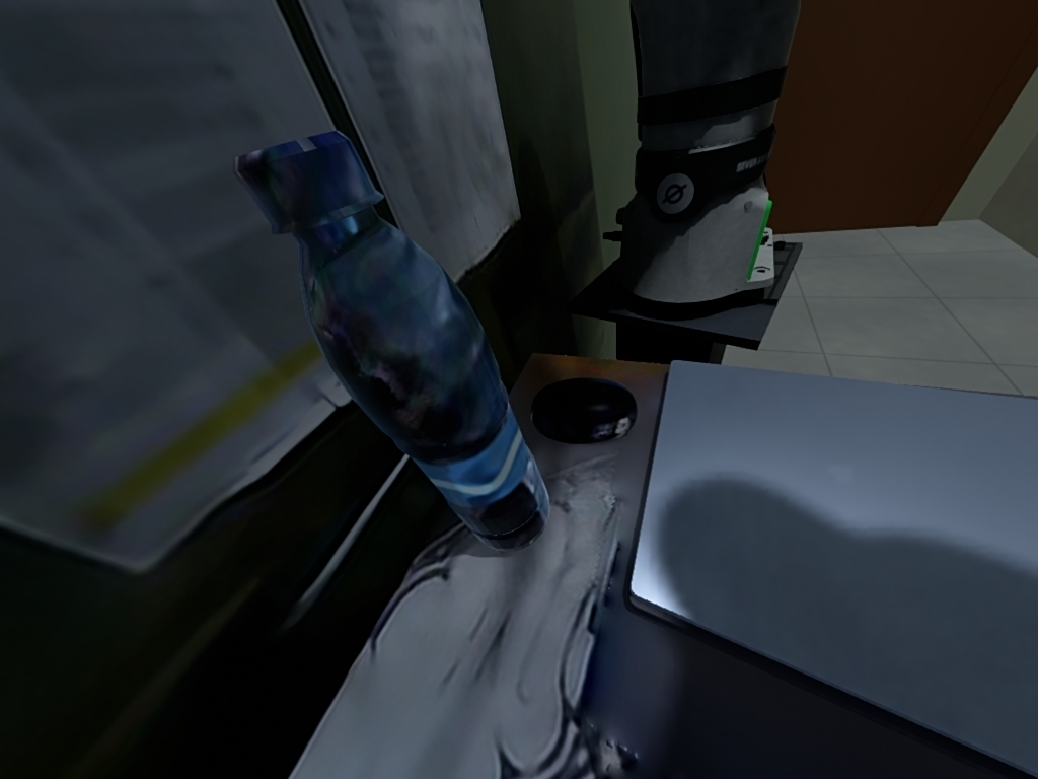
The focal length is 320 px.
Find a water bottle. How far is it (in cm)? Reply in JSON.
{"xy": [400, 358], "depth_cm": 10.4}
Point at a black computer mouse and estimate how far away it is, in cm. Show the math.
Location: (567, 423)
Endpoints: (530, 410), (637, 410)
Size in the image = 637 - 530 = 107 px
True size ≈ 9.2 cm
Depth = focal length × true size / size in the image = 320 × 9.2 / 107 = 27.5 cm
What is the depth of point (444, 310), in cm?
10.9
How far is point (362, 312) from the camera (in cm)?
9.6
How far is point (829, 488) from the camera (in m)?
0.196
